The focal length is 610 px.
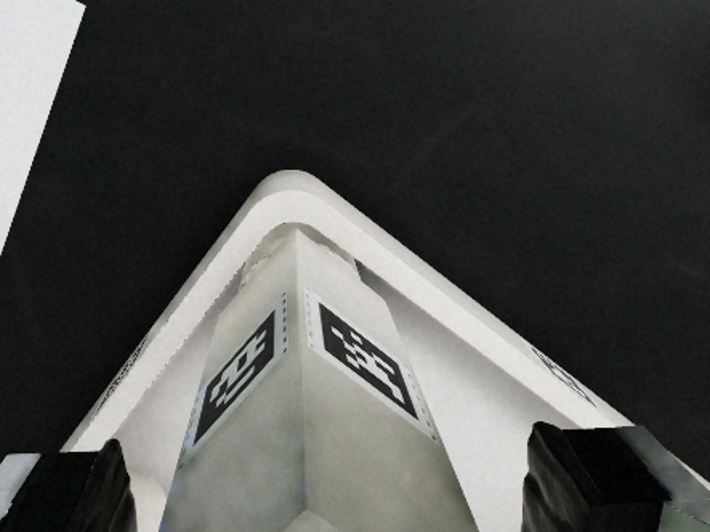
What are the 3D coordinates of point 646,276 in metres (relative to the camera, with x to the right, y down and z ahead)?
(0.092, 0.004, 0.195)

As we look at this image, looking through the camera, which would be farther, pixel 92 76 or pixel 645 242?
pixel 645 242

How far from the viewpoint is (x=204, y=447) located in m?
0.087

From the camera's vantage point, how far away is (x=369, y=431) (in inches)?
3.01

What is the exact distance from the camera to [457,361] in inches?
7.47

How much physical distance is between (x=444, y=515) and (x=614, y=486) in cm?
2.0

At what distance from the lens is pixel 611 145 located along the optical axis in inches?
7.13

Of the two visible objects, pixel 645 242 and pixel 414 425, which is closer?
pixel 414 425

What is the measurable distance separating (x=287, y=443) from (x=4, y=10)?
14.7cm

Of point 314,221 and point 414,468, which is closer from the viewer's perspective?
point 414,468

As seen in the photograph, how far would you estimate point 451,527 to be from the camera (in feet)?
0.233

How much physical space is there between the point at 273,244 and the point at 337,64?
0.052m

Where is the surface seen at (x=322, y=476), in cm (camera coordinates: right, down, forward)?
(-0.3, 2.1, 5.9)

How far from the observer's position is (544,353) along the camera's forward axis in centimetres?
20.0

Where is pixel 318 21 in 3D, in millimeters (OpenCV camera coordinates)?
(-10, -64, 163)

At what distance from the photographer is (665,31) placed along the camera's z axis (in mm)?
173

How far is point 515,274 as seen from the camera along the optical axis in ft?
0.625

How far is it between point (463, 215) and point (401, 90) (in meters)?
0.041

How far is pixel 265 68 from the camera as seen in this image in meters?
0.165

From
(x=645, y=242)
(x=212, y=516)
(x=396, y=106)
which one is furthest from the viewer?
(x=645, y=242)

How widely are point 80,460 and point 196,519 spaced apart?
0.016 meters

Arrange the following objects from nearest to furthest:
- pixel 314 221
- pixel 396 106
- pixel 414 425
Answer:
1. pixel 414 425
2. pixel 314 221
3. pixel 396 106

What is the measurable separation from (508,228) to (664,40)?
0.065 m
